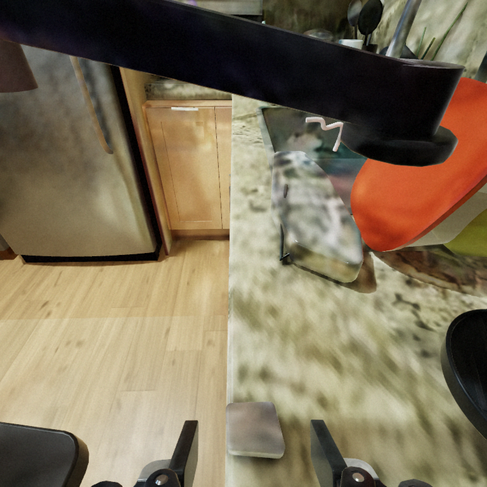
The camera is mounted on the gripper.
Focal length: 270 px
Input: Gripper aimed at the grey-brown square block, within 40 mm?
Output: Yes
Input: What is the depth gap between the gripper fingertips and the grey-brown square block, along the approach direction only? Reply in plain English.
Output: Around 21 mm to go.
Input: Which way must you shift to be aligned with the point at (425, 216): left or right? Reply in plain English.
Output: Confirmed: right.
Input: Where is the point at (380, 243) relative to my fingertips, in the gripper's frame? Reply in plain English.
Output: In gripper coordinates, the offset from the fingertips to the point at (380, 243) is 152 mm right, 118 mm up and 150 mm forward.
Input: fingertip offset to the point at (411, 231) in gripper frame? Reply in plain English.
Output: Move 165 mm right, 127 mm up and 112 mm forward.
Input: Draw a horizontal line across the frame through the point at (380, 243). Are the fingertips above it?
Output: No.
